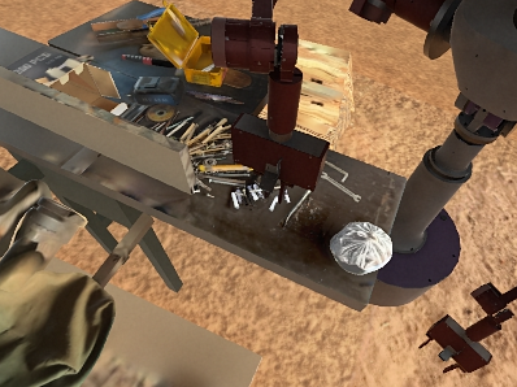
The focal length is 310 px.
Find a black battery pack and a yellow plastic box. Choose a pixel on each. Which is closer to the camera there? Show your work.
Black battery pack: at (157, 91), depth ≈ 78.7 cm
Yellow plastic box: at (185, 37), depth ≈ 88.7 cm
Compare the depths: 78.7 < 88.7
Answer: black battery pack
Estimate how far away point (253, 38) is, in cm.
35.3
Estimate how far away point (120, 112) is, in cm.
78.7
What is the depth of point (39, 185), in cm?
73.0
